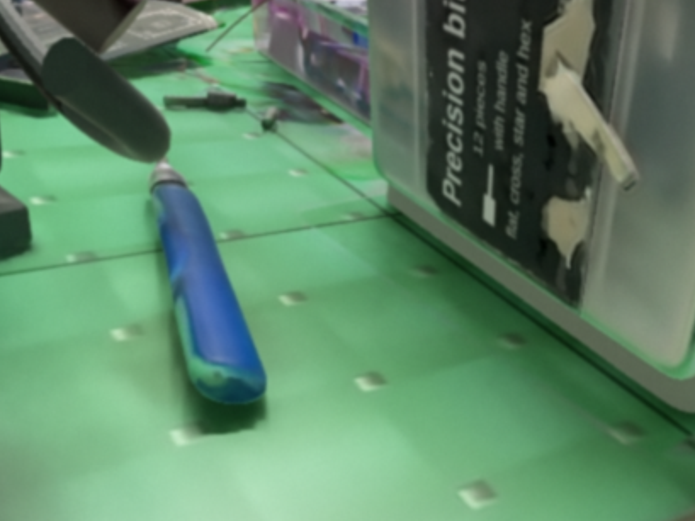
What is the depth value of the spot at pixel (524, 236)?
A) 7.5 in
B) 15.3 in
A) 7.5 in

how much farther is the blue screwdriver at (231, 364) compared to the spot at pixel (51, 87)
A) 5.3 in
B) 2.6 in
B) 2.6 in

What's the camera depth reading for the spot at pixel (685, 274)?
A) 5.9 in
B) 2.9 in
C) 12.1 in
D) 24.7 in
A) 5.9 in

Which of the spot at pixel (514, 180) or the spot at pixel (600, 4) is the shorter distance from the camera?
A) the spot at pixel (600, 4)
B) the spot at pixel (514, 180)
A) the spot at pixel (600, 4)

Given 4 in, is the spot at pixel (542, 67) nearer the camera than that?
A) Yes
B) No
B) No

